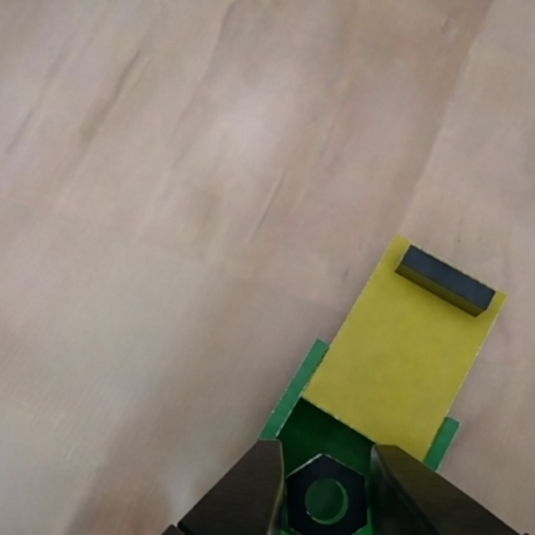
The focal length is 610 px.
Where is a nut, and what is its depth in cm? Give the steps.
Position in the image: (357, 505)
Edge pixels: (285, 494), (365, 494)
Size in the image = 365 - 285 = 80 px
Real size ≈ 1.3 cm
Depth = focal length * real size / size in the image = 610 * 1.3 / 80 = 9.9 cm
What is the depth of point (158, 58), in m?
0.194
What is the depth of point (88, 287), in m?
0.172
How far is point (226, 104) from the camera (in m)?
0.189
